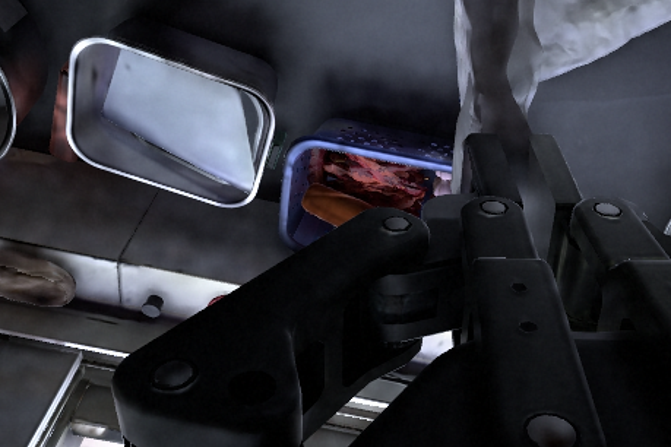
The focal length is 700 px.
Straight-line range from the fingertips to the rectangular metal container near (111, 140): 392 mm.
